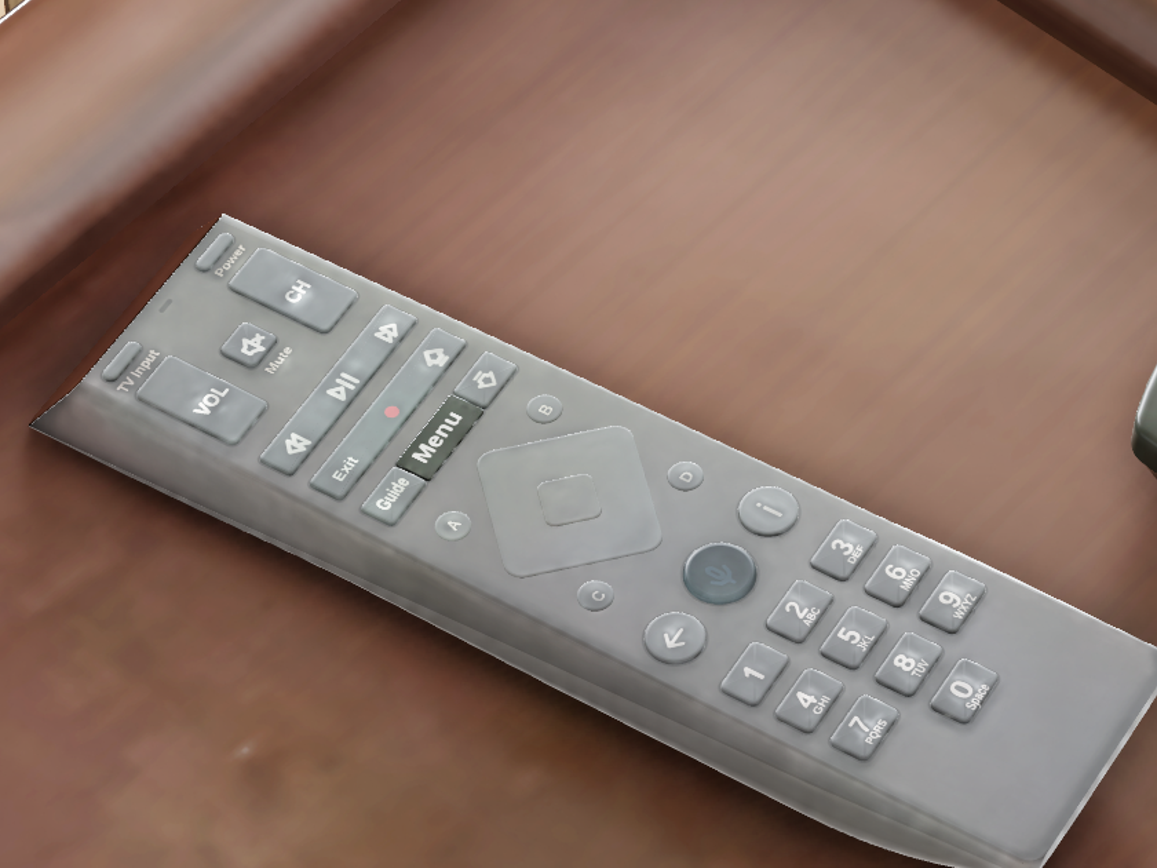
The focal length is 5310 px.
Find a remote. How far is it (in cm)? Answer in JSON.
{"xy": [256, 434], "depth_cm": 82.3}
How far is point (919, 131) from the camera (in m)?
0.885
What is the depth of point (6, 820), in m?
0.796
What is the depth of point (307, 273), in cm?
84.3
